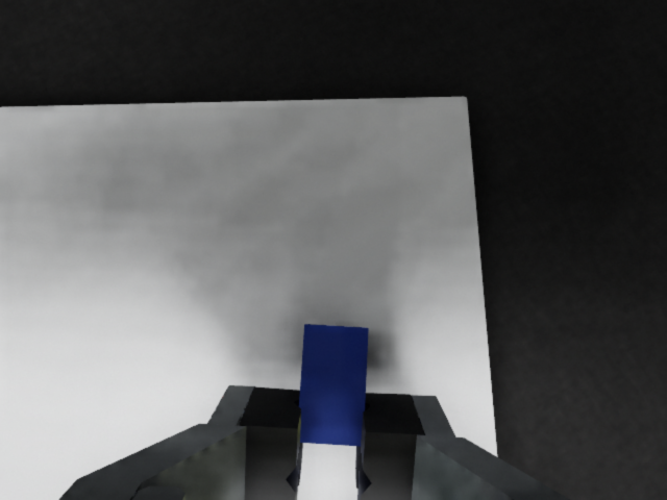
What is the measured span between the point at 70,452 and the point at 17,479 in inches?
0.50

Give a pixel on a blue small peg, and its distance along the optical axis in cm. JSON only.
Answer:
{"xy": [321, 372], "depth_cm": 8.1}

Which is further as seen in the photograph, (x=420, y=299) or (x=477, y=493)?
(x=420, y=299)

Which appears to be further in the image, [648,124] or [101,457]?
[648,124]

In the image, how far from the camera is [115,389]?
0.345 feet

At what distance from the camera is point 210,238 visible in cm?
11.1

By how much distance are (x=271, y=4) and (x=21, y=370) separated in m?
0.12

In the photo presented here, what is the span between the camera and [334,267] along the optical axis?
4.34 inches

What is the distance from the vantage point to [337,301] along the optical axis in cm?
10.9

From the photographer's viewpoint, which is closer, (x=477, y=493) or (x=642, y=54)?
(x=477, y=493)

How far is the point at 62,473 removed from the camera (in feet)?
0.33

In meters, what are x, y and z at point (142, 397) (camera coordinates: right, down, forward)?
(-0.044, 0.034, 0.105)

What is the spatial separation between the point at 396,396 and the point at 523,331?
47 millimetres

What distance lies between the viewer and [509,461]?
0.11m

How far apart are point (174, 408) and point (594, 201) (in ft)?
0.39

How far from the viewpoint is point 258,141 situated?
0.12m

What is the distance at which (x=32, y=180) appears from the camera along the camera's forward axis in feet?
0.37

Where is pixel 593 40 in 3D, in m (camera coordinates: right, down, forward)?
(0.074, -0.060, 0.129)
